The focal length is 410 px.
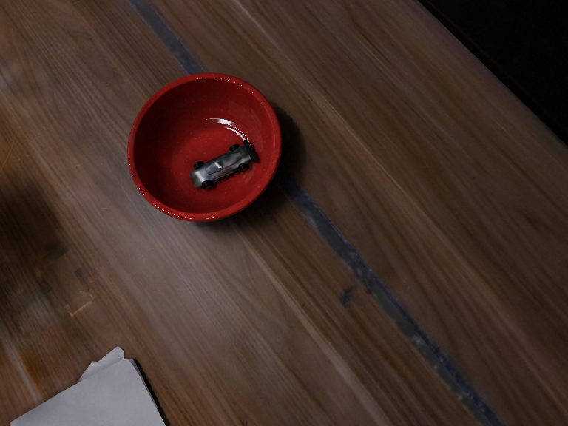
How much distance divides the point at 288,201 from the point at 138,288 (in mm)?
194

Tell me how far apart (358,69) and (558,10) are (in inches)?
7.88

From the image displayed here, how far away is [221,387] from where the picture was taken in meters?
0.43

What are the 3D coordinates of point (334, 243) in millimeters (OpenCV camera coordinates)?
(56, 34, 455)

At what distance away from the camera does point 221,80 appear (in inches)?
17.71

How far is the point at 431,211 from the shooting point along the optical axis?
45.3cm

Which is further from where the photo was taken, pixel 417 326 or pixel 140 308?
pixel 140 308

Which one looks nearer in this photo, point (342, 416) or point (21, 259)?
point (342, 416)

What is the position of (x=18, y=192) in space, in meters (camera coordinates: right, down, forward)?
(-0.320, -0.025, 0.501)

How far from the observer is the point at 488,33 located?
46.5cm

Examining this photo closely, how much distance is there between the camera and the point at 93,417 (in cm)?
42.6

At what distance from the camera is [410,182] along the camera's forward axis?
1.515 ft

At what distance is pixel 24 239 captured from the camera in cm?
48.8

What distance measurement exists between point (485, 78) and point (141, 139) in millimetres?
397

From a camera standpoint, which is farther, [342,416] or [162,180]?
[162,180]

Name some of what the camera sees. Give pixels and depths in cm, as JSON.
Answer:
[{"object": "red bowl", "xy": [176, 129], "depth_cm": 48.6}]

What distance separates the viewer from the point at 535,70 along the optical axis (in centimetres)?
44.3

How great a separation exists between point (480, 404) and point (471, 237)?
0.549 ft
